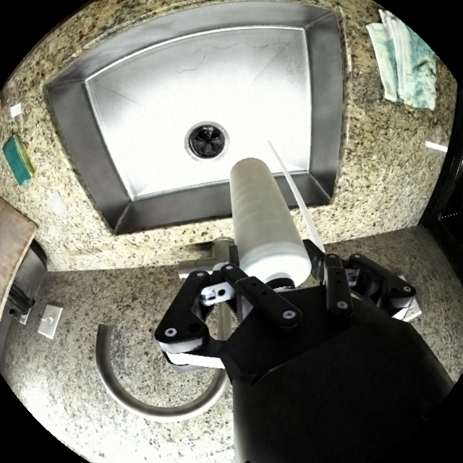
Input: the black sink stopper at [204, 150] less than 470 millimetres from the end effector fingertips
Output: Yes
